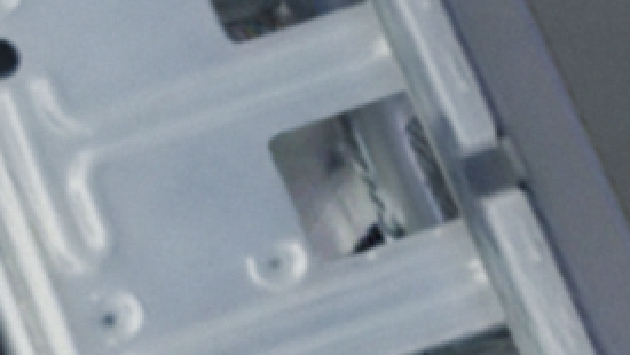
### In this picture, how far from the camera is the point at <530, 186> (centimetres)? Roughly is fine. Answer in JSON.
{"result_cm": 69}

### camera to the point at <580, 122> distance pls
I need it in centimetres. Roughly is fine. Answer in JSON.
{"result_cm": 70}

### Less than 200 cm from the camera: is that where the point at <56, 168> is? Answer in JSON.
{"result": true}

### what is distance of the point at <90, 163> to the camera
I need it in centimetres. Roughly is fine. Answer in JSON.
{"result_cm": 70}

